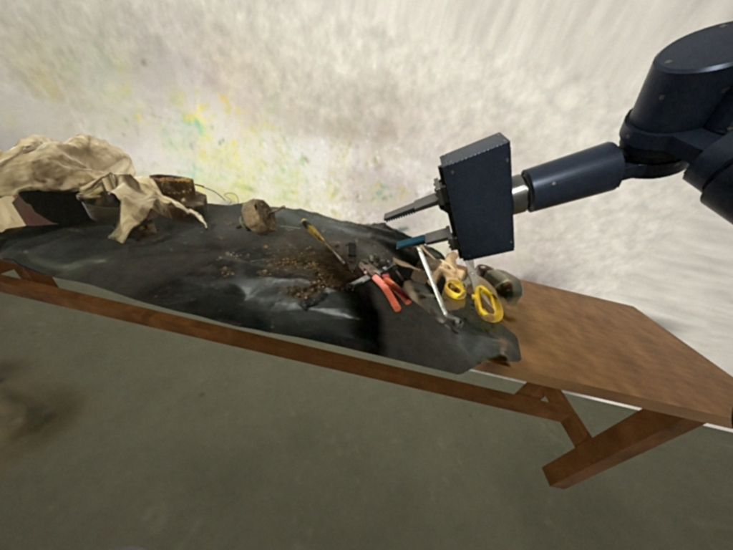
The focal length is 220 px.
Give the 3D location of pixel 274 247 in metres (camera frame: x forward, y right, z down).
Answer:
(0.560, -0.229, -0.069)

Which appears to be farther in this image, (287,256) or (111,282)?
(287,256)

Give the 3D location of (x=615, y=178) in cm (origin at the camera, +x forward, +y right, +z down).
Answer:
(25.2, 27.9, -10.8)

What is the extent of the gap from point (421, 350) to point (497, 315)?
0.545ft

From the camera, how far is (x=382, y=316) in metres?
0.434

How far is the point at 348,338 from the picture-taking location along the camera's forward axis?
1.225ft

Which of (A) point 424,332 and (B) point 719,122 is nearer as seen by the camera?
(B) point 719,122

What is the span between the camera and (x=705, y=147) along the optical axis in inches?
7.62

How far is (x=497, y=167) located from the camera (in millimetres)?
267

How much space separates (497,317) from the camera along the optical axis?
0.420 metres

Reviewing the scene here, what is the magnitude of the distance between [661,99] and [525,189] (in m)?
0.115

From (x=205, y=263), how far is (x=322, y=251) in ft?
0.837

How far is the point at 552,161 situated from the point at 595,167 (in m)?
0.041

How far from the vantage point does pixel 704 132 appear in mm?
199

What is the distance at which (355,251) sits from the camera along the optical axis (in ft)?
1.998

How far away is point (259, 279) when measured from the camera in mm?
446

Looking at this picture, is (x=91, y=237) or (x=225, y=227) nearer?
(x=91, y=237)
